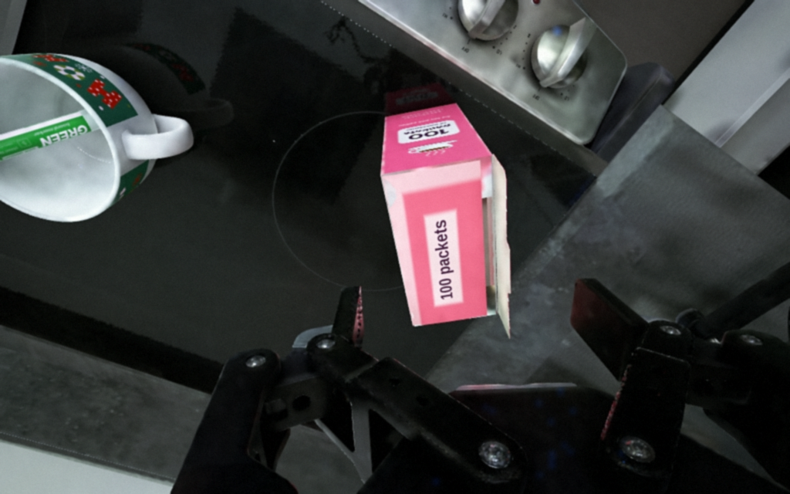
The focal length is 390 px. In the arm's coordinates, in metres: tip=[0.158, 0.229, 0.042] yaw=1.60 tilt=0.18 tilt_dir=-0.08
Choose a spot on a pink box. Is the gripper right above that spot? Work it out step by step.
Pink box: pixel (444, 191)
Spot straight below the gripper: (440, 207)
Error right in the image ≈ 0.002 m
Error up in the image ≈ 0.010 m
Image right, in the arm's axes = (cos(yaw), sin(yaw)) = (cos(1.60), sin(1.60)) = (-0.029, 1.000)
Image up, in the arm's axes = (-sin(yaw), cos(yaw)) = (-1.000, -0.029)
Move = error right · image right + error up · image up = 0.002 · (-0.029, 1.000) + 0.010 · (-1.000, -0.029) = (-0.010, 0.002) m
New position = tip + move = (0.158, 0.229) + (-0.010, 0.002) = (0.148, 0.231) m
Length of the move = √((-0.010)² + 0.002²) = 0.010 m
Lined up (within 0.02 m)? 0.010 < 0.02, so yes
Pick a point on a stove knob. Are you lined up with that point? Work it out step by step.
Stove knob: pixel (562, 45)
Spot straight below the gripper: (440, 207)
Error right in the image ≈ 0.118 m
Error up in the image ≈ 0.080 m
Image right, in the arm's axes = (cos(yaw), sin(yaw)) = (cos(1.60), sin(1.60)) = (-0.029, 1.000)
Image up, in the arm's axes = (-sin(yaw), cos(yaw)) = (-1.000, -0.029)
Move = error right · image right + error up · image up = 0.118 · (-0.029, 1.000) + 0.080 · (-1.000, -0.029) = (-0.083, 0.116) m
New position = tip + move = (0.158, 0.229) + (-0.083, 0.116) = (0.075, 0.345) m
Length of the move = √((-0.083)² + 0.116²) = 0.143 m
Lined up (within 0.02 m)? 0.143 ≥ 0.02, so no
